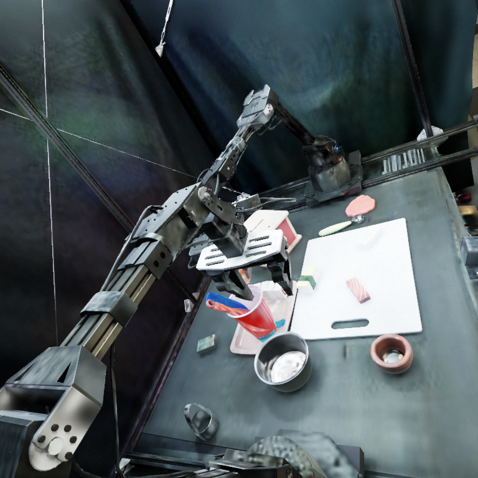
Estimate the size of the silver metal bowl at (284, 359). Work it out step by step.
True span ≈ 11.9 cm
Edges: (275, 334), (290, 391)
Span in the image = √((290 − 275)² + (391 − 334)²) = 59 px
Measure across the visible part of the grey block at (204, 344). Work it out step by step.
True span ≈ 5.7 cm
Edges: (197, 348), (217, 340)
Span in the image = √((217 − 197)² + (348 − 340)²) = 22 px
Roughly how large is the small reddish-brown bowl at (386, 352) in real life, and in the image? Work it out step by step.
True span ≈ 7.0 cm
Edges: (391, 333), (391, 373)
Span in the image = 373 − 333 = 40 px
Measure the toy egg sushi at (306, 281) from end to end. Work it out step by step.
True span ≈ 8.3 cm
Edges: (301, 293), (315, 265)
Span in the image = √((315 − 301)² + (293 − 265)²) = 31 px
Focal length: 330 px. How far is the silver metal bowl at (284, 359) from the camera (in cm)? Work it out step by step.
Depth = focal length × true span / span in the image = 330 × 11.9 / 59 = 66.6 cm
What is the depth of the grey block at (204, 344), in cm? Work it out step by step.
Depth = focal length × true span / span in the image = 330 × 5.7 / 22 = 85.5 cm
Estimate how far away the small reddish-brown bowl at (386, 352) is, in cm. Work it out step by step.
Depth = focal length × true span / span in the image = 330 × 7.0 / 40 = 57.8 cm
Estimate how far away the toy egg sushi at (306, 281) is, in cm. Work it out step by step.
Depth = focal length × true span / span in the image = 330 × 8.3 / 31 = 88.4 cm
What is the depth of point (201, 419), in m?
0.704
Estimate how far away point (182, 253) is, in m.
1.071
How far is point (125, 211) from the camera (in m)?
0.913
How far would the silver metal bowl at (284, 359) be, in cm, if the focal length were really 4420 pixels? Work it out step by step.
Depth = focal length × true span / span in the image = 4420 × 11.9 / 59 = 891.5 cm
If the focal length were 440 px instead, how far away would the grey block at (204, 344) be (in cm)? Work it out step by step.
Depth = focal length × true span / span in the image = 440 × 5.7 / 22 = 114.0 cm
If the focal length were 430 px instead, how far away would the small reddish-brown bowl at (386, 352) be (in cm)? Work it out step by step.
Depth = focal length × true span / span in the image = 430 × 7.0 / 40 = 75.2 cm
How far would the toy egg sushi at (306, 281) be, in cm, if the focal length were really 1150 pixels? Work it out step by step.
Depth = focal length × true span / span in the image = 1150 × 8.3 / 31 = 307.9 cm
